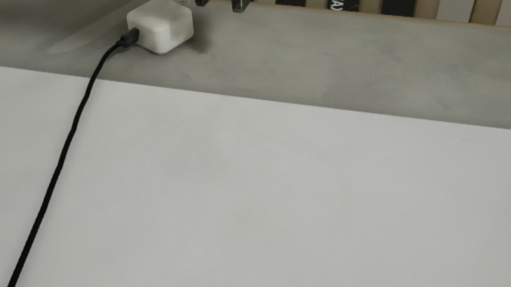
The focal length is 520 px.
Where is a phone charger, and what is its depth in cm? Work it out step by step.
Position in the image: (164, 16)
Opposite edges: (138, 37), (190, 9)
Apparent size = sqrt((190 - 138)^2 + (37 - 9)^2) = 59 px
Actual size ≈ 5.2 cm
Distance from the camera = focal length * actual size / apparent size = 520 * 5.2 / 59 = 45.8 cm
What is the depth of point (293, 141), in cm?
36.1
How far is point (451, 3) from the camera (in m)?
1.329
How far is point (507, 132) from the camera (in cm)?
36.0
